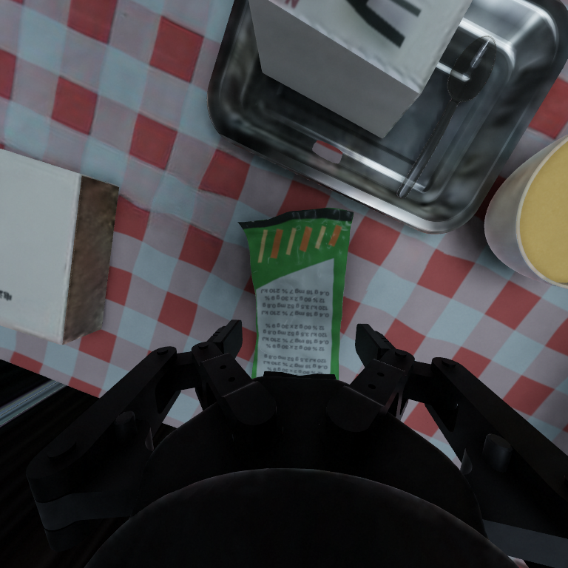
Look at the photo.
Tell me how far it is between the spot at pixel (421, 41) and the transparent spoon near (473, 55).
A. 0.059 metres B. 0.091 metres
B. 0.091 metres
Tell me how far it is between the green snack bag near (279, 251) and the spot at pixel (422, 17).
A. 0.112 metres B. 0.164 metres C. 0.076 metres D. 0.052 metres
B. 0.164 metres
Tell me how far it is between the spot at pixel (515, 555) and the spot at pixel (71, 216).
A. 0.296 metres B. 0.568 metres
A. 0.296 metres
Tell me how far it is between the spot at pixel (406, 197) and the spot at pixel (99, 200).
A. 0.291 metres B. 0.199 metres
A. 0.291 metres
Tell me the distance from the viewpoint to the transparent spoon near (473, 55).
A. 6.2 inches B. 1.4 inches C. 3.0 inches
A. 6.2 inches
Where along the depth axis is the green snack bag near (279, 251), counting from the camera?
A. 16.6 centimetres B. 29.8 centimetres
A. 16.6 centimetres
